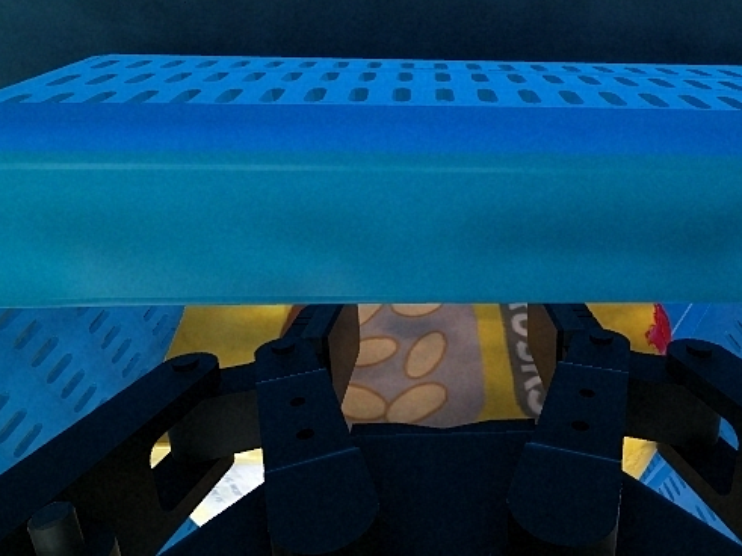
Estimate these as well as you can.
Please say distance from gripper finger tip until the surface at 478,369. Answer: Distance is 1.1 in.
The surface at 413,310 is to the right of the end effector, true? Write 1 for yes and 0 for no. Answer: 0
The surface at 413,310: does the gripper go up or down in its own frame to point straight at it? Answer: Move the gripper down.
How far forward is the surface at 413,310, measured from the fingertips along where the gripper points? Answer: 1.3 in more.
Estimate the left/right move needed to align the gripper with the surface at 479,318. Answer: Estimate: 0.5 in to the right.
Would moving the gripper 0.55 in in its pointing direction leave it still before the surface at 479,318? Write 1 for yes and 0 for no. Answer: 1
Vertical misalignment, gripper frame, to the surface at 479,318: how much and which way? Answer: Just 0.5 in down.
